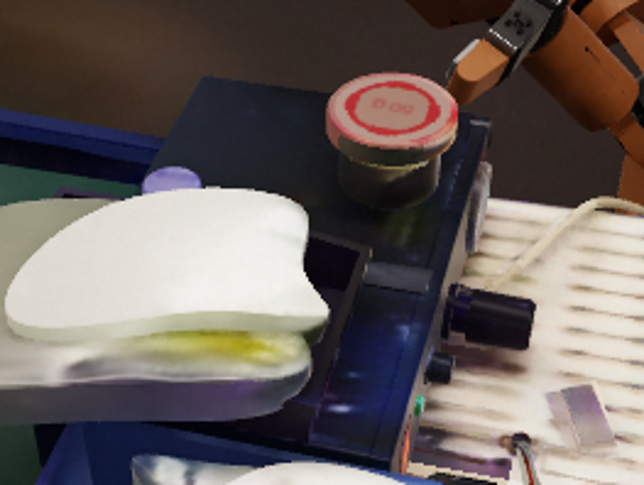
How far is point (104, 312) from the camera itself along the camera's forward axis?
567 millimetres

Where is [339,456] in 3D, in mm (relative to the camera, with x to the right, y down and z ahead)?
(7, 91, 591)

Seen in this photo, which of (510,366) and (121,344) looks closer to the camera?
(121,344)

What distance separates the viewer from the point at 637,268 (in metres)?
0.772

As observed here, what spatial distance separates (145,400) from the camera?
0.556m

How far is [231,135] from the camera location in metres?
0.761

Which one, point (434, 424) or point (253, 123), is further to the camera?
point (253, 123)

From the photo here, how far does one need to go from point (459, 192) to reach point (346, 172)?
2.41 inches

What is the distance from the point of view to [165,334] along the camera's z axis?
1.872 feet

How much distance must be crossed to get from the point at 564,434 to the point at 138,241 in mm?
230

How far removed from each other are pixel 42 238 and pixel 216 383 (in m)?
0.127

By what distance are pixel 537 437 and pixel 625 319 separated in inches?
3.89

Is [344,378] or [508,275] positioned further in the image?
[508,275]

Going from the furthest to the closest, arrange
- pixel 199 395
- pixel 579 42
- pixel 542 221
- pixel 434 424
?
pixel 579 42 → pixel 542 221 → pixel 434 424 → pixel 199 395

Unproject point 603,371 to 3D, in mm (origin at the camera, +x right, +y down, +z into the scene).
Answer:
(141, 65, 713)

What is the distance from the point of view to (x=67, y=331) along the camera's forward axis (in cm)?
56.3

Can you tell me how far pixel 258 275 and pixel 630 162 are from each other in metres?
1.011

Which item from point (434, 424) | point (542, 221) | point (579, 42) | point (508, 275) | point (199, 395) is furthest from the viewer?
point (579, 42)

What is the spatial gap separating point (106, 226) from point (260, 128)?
176 mm

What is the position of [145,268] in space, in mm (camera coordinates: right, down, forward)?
(-75, 11, 589)

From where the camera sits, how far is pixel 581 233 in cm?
79.5

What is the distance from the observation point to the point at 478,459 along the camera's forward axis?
0.668 metres

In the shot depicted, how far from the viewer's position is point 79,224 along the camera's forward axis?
0.614 m
